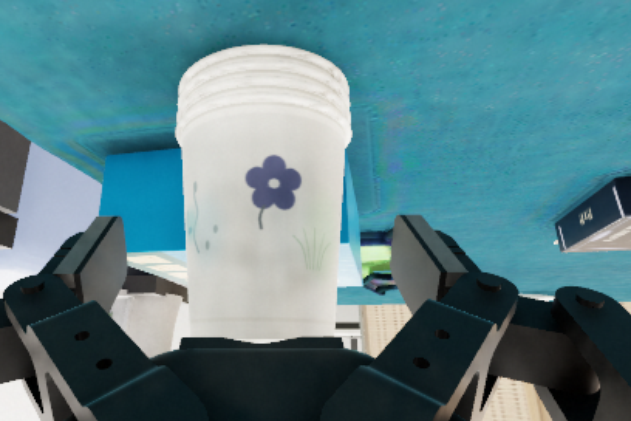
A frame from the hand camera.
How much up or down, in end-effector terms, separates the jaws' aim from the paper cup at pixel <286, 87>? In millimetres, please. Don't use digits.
forty-four millimetres up
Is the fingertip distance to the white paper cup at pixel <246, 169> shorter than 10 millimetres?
no
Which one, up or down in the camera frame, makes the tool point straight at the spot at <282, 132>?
up
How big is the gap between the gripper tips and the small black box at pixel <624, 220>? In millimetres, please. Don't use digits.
two hundred sixty-nine millimetres
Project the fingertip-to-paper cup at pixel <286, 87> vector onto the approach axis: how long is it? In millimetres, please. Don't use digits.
thirty millimetres
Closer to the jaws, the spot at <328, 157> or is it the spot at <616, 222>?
the spot at <328, 157>
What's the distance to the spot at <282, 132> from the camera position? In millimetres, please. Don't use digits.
one hundred sixty-three millimetres
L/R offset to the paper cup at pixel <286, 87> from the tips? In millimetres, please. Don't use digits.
ten millimetres right
